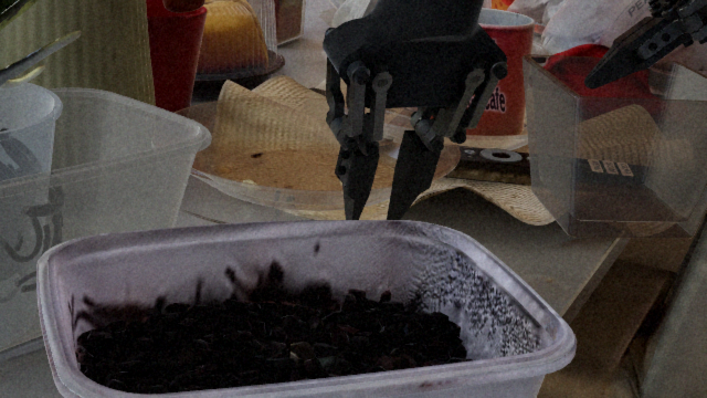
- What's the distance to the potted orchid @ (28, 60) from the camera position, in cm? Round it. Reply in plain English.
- The depth is 46 cm.
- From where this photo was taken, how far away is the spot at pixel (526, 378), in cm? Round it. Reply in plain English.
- Roughly 37 cm.
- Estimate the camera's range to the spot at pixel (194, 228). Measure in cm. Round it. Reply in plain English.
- Somewhere near 45 cm.
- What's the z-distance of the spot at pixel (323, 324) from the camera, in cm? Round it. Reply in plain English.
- Somewhere near 45 cm.
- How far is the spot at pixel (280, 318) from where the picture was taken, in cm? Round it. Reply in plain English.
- Depth: 46 cm.
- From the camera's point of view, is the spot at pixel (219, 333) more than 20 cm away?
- Yes
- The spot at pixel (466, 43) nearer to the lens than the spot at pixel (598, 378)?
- Yes
